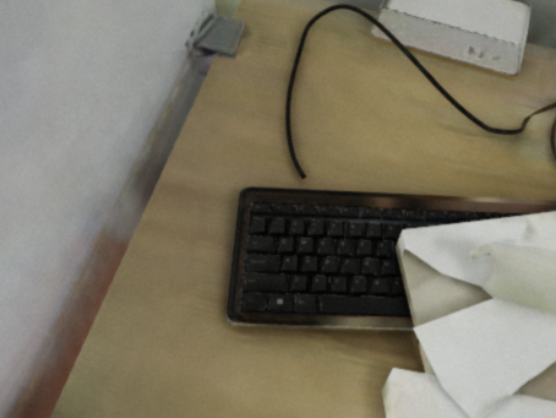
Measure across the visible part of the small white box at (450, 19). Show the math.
Real size ≈ 17.8 cm
Opposite edges: (382, 1), (526, 40)
Size in pixels = √((526 − 382)² + (40 − 1)²) = 149 px
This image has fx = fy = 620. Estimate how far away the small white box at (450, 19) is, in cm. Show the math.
Depth = focal length × real size / size in pixels = 620 × 17.8 / 149 = 74.1 cm
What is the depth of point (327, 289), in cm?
57.8
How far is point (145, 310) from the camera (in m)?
0.571
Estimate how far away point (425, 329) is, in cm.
52.0
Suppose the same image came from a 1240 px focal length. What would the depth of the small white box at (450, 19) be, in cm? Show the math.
Depth = focal length × real size / size in pixels = 1240 × 17.8 / 149 = 148.1 cm
